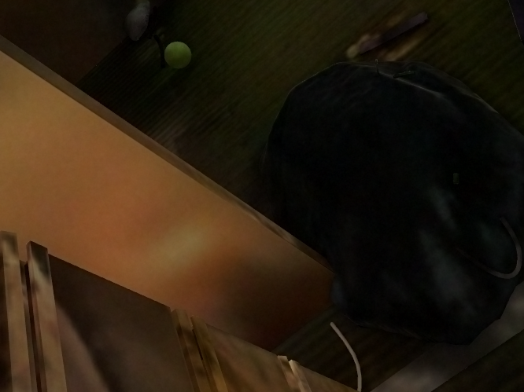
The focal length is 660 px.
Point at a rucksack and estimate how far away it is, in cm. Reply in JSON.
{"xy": [453, 175], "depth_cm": 89.2}
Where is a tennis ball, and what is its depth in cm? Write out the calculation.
Position in the image: (178, 53)
Opposite edges: (177, 41), (177, 69)
Span in pixels = 69 - 41 = 28 px
True span ~ 6.6 cm
Distance from the camera = focal length * true span / span in pixels = 660 * 6.6 / 28 = 155.6 cm
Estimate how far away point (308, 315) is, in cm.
105.1
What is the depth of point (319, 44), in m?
1.382
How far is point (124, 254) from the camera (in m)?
0.819
